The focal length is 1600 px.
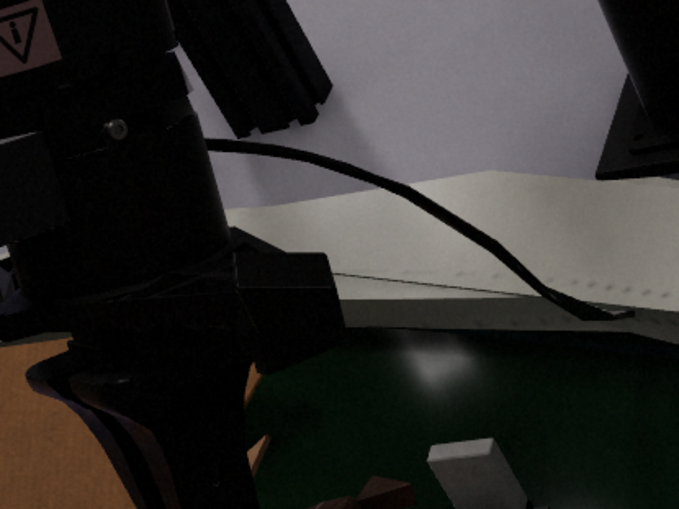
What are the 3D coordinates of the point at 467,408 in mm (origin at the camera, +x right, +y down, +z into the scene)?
(56, 68, 705)

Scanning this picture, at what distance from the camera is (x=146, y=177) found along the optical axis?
0.40 meters

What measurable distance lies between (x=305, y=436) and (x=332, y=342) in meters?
0.39

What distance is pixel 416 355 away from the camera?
75.0 cm

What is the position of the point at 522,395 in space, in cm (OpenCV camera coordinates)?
(8.0, 6.1, 69.5)

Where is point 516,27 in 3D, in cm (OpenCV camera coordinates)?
(10.7, -13.7, 99.1)

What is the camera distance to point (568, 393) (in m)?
0.68

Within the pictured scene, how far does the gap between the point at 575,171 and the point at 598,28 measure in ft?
0.44

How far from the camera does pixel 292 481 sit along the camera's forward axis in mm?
720

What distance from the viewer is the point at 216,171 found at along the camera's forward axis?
102.6 cm

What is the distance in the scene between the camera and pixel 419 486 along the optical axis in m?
0.68

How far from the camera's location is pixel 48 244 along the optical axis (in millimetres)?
397

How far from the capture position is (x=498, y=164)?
885mm

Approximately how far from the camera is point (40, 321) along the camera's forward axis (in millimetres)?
399
